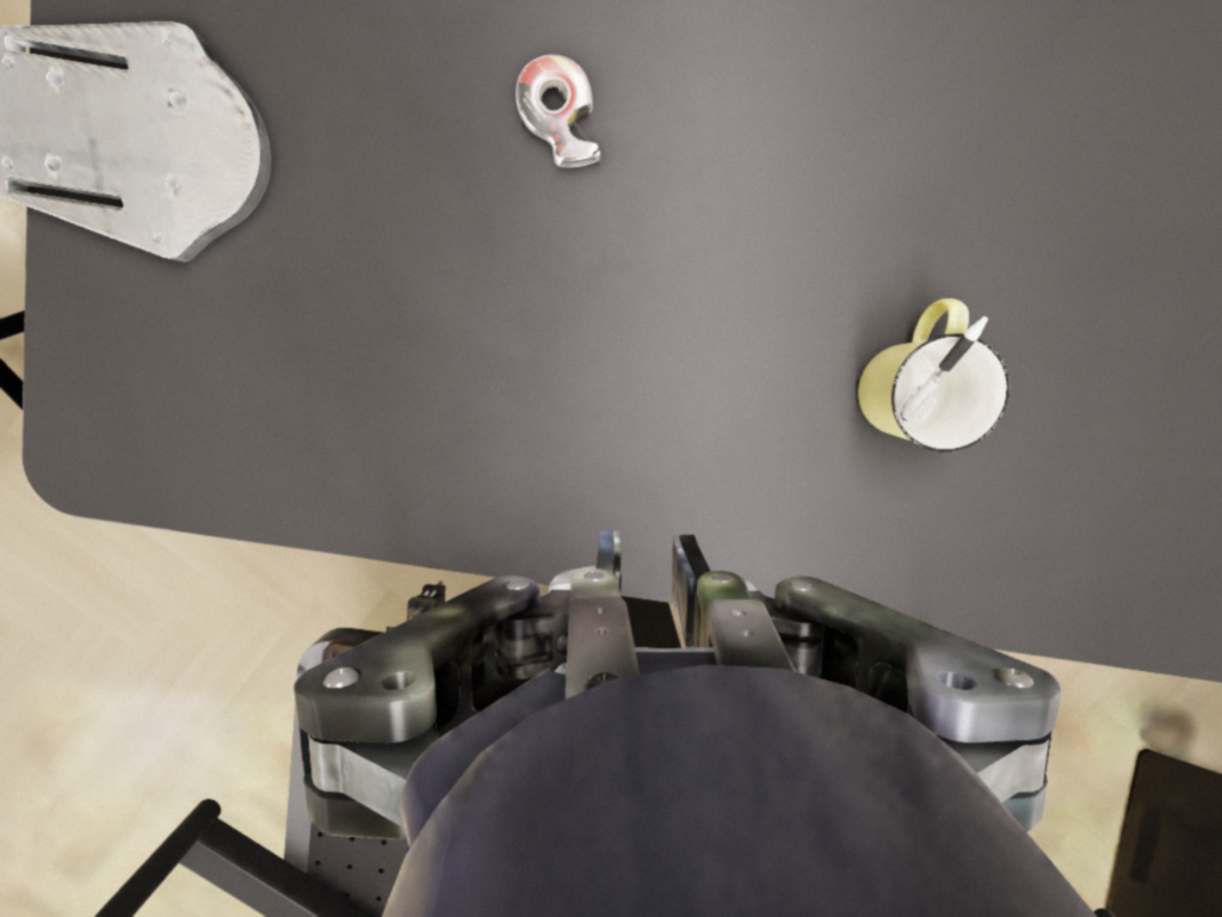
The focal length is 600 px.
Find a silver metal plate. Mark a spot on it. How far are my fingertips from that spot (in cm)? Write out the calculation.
Where the fingertips would meet: pixel (646, 565), depth ≈ 19.6 cm
Silver metal plate: pixel (166, 178), depth ≈ 52.3 cm
Forward = object depth − fingertip depth = 52.3 − 19.6 = 32.7 cm
Right of the fingertips ≈ -39.6 cm
Down from the fingertips ≈ -27.6 cm
Distance = √(forward² + right² + down²) = √(32.7² + (-39.6)² + (-27.6)²) = 58.3 cm
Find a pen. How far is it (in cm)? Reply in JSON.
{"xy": [923, 394], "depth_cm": 52.6}
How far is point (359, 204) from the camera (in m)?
0.546
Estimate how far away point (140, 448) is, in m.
0.575
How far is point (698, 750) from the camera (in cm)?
5.0
